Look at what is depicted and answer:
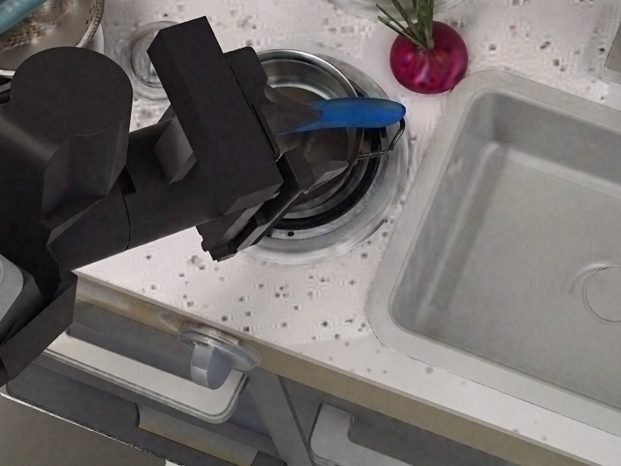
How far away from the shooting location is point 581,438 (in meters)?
1.063

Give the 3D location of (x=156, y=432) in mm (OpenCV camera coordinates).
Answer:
(-134, 173, 1623)

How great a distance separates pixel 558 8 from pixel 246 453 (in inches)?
21.33

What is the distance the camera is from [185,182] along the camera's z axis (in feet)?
3.101

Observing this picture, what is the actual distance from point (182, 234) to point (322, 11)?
166 millimetres

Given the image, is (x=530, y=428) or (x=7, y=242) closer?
(x=7, y=242)

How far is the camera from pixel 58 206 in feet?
2.905

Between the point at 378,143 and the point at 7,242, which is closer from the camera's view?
the point at 7,242

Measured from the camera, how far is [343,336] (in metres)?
1.093

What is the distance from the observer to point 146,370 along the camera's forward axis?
123.3cm

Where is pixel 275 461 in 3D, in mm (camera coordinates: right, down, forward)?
(-28, 182, 1493)

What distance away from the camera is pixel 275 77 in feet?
3.686

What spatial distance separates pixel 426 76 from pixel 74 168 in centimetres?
31.5

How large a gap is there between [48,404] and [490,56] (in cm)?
55.7

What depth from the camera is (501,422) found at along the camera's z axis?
107.0 centimetres

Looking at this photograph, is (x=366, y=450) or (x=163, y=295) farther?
(x=366, y=450)

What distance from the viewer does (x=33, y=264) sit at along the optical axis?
908 mm
